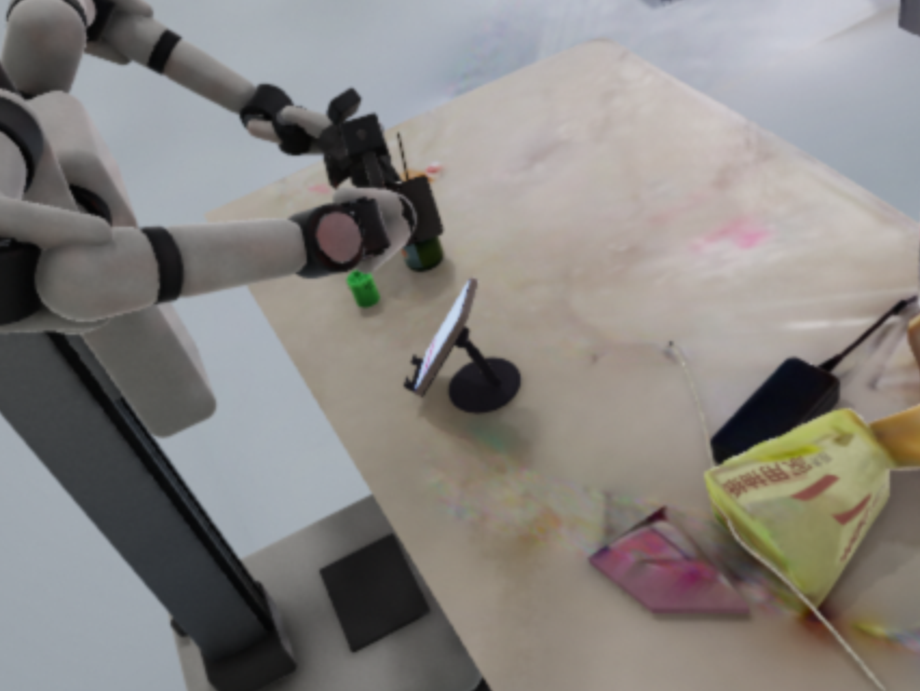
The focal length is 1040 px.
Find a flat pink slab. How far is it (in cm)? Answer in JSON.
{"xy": [651, 547], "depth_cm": 113.0}
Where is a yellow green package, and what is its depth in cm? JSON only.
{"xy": [832, 499], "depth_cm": 106.3}
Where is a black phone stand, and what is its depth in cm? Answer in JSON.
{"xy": [478, 387], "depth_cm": 135.6}
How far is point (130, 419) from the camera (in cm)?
140.8
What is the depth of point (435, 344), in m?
1.331
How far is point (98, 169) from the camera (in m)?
1.105
